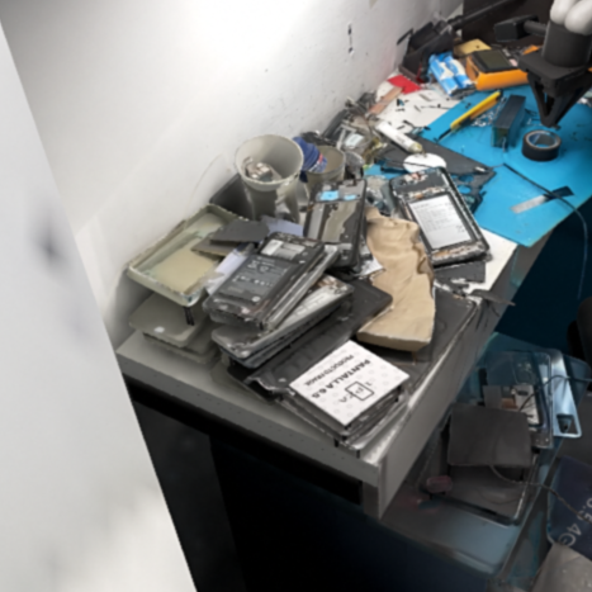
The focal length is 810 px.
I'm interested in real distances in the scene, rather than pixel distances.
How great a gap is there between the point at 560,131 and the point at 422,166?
0.719 ft

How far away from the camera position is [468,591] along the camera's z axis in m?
0.953

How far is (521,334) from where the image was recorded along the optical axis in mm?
1928

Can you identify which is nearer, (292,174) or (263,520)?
(292,174)

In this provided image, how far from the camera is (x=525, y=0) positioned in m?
1.299

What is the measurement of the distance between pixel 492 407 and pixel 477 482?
0.336 ft

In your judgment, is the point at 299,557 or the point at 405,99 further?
the point at 405,99

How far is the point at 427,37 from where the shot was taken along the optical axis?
128.9 centimetres

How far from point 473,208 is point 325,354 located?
12.96 inches

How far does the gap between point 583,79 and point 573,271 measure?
3.674 feet

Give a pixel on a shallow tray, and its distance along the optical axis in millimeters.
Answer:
(181, 285), 882 millimeters

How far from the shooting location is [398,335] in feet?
2.832

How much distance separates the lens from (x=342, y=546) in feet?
3.460

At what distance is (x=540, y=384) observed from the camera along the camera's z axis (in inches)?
41.80

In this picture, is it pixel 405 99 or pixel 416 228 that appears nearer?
pixel 416 228

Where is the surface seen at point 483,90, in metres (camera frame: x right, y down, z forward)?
(0.291, -0.318, 1.271)

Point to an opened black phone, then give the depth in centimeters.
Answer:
(285, 266), 88.7 centimeters

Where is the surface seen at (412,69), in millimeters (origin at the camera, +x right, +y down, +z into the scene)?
(186, -362, 1304)

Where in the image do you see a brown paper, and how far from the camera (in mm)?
[412, 279], 923 mm

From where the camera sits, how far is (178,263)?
0.911 m
